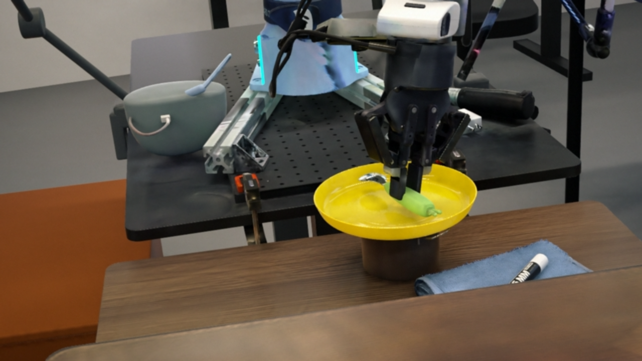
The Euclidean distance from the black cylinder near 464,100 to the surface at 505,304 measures 0.738 m.
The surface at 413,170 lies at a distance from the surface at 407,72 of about 0.120 m.
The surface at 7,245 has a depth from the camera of 2.165 m.
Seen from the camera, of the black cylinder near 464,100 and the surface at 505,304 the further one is the black cylinder near 464,100.
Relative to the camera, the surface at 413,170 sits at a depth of 1.054 m.
